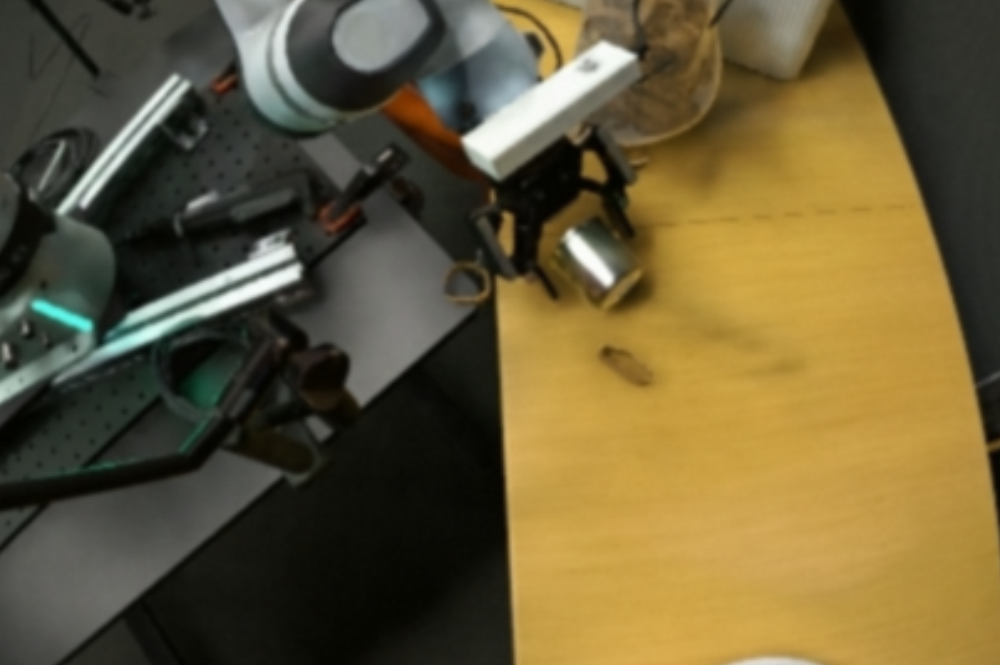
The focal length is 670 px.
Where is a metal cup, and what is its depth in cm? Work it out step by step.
Location: (584, 269)
Opposite edges: (573, 287), (620, 240)
Size in the image = √((620 - 573)² + (287 - 240)²) = 66 px
True size ≈ 5.6 cm
Distance = focal length · true size / size in the image = 670 · 5.6 / 66 = 56.8 cm
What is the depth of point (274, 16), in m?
0.485
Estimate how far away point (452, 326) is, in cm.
60.5
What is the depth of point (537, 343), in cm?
59.2
